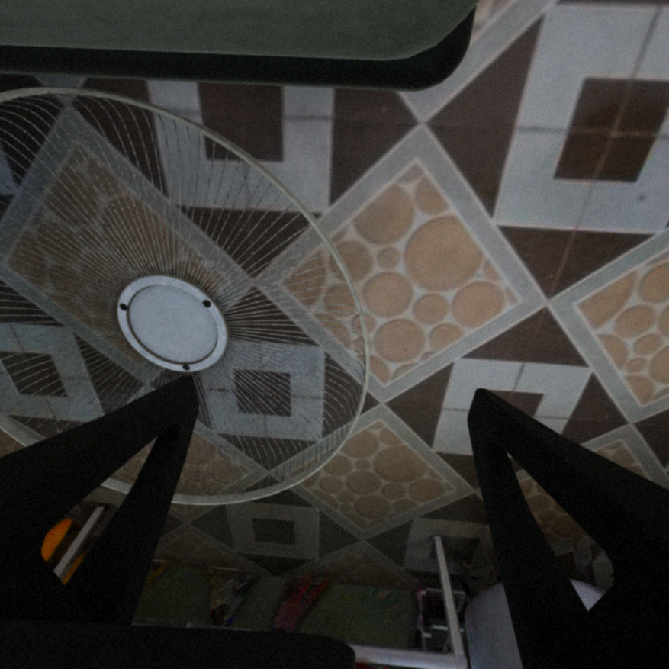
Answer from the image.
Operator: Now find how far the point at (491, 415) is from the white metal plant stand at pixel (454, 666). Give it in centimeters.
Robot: 52.5 cm
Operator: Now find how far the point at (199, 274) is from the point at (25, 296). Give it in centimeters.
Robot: 19.7 cm
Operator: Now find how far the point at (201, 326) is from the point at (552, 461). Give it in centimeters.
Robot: 39.0 cm
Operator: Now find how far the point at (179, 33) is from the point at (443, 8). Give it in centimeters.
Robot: 9.8 cm
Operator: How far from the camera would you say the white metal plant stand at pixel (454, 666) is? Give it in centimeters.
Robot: 44.6 cm
